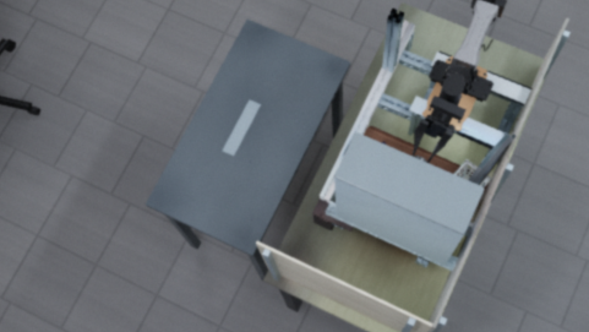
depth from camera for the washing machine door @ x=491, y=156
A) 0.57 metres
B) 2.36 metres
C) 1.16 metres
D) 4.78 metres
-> B) 2.36 metres
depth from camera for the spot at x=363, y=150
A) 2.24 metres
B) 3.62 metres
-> A) 2.24 metres
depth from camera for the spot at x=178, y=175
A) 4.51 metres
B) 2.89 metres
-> B) 2.89 metres
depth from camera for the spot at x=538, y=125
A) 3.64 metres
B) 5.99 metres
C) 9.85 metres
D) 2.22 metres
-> A) 3.64 metres
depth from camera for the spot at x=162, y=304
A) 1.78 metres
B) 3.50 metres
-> B) 3.50 metres
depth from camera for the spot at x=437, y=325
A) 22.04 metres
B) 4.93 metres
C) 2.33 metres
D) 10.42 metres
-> C) 2.33 metres
